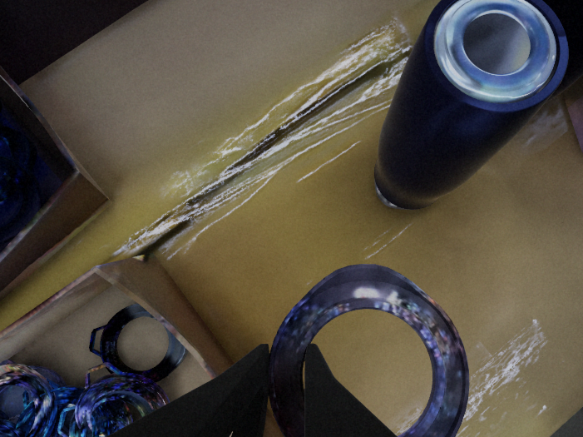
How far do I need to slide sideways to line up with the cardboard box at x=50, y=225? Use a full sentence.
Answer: Seen from the wrist camera, the cardboard box at x=50, y=225 is offset from the fingertips by 20 centimeters to the left.
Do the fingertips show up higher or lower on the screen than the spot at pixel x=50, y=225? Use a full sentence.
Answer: The fingertips are lower in the picture.
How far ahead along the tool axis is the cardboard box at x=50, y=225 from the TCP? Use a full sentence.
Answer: Only counting the approach direction, the cardboard box at x=50, y=225 is forward of the fingertip plane by 16 centimeters.
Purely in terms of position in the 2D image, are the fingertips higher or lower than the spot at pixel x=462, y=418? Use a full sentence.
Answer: The fingertips are higher in the 2D image.
